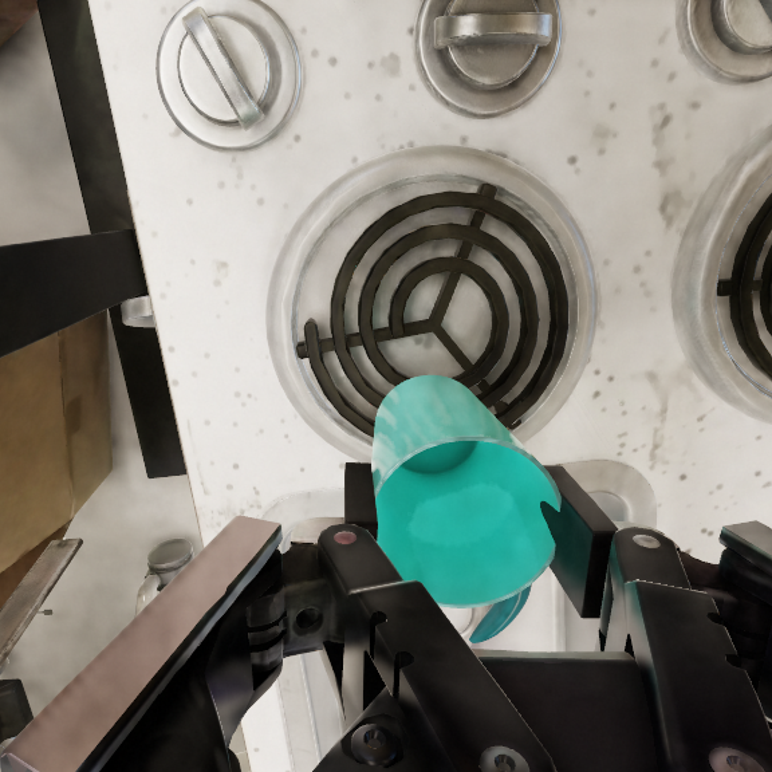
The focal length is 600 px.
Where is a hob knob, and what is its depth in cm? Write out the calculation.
Location: (487, 39)
Endpoints: (434, 44), (546, 44)
Size in the image = 546 - 434 = 112 px
Real size ≈ 4.0 cm
Depth = focal length · real size / size in the image = 600 · 4.0 / 112 = 21.4 cm
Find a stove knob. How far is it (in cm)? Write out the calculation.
Location: (205, 66)
Endpoints: (176, 59), (271, 78)
Size in the image = √((271 - 176)² + (78 - 59)²) = 97 px
Real size ≈ 3.4 cm
Depth = focal length · real size / size in the image = 600 · 3.4 / 97 = 21.0 cm
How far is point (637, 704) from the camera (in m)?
0.081
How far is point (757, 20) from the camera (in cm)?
20.7
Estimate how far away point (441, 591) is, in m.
0.158
